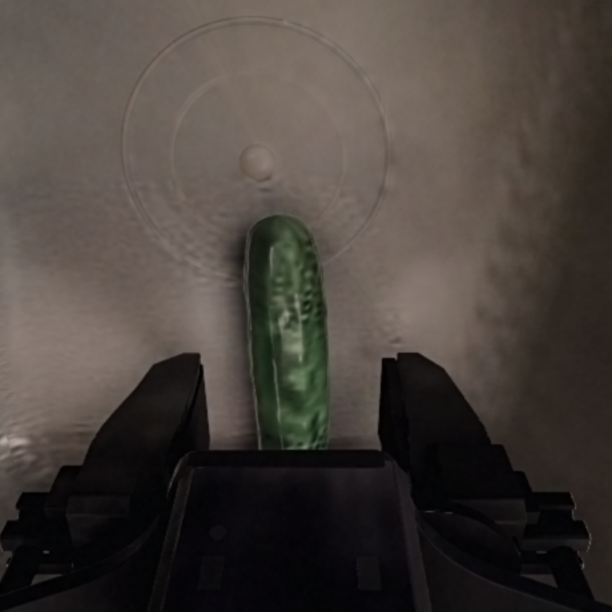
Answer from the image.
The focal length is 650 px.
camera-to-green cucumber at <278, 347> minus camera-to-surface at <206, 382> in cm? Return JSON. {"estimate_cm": -2.8}
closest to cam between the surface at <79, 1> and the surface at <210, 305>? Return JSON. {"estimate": "surface at <79, 1>"}
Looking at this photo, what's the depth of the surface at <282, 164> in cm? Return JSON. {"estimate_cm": 14.6}
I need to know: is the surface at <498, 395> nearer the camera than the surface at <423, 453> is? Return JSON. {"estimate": false}
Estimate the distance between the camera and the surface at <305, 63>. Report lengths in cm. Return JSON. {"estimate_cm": 13.5}
